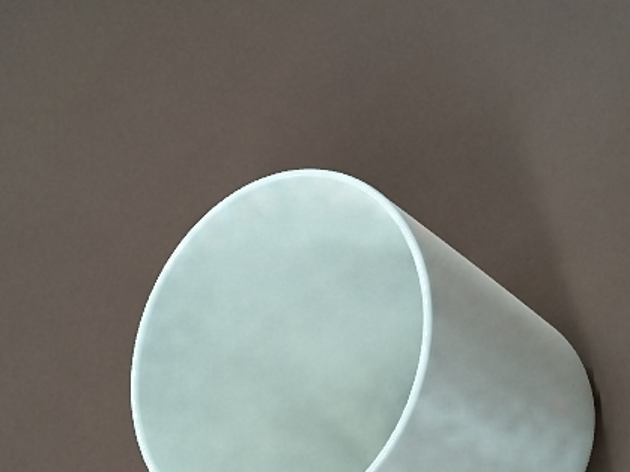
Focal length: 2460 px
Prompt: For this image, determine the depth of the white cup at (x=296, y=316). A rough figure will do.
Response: About 22 inches.

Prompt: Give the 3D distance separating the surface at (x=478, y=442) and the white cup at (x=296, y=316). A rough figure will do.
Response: About 3 inches.

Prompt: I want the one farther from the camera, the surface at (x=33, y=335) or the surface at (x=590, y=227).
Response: The surface at (x=33, y=335).

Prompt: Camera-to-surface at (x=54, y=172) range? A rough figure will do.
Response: About 27 inches.

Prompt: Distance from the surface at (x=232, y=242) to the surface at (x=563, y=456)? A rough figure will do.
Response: About 3 inches.

